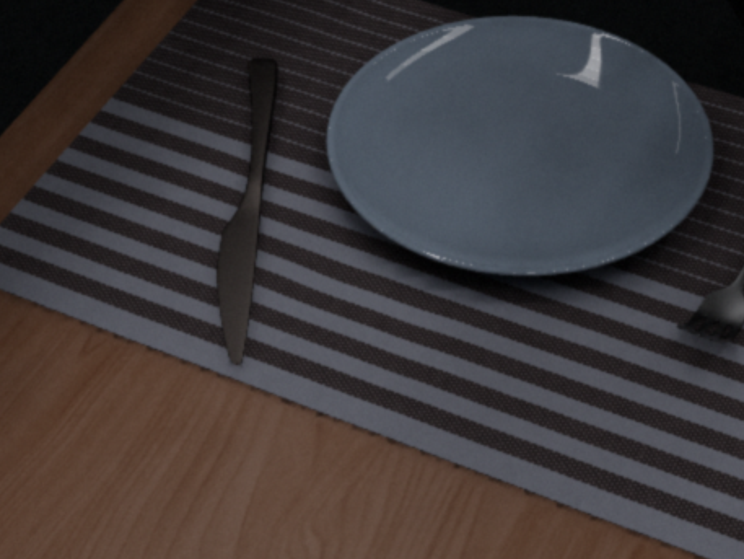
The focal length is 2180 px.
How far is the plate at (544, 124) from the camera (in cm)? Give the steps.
Actual size ≈ 20.0 cm
Opposite edges: (327, 145), (712, 145)
Size in pixels = 712 - 327 = 385 px
Depth = focal length · actual size / size in pixels = 2180 · 20.0 / 385 = 113.2 cm
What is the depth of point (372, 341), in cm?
106.6
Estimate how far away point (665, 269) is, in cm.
109.5
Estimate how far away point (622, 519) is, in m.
0.987
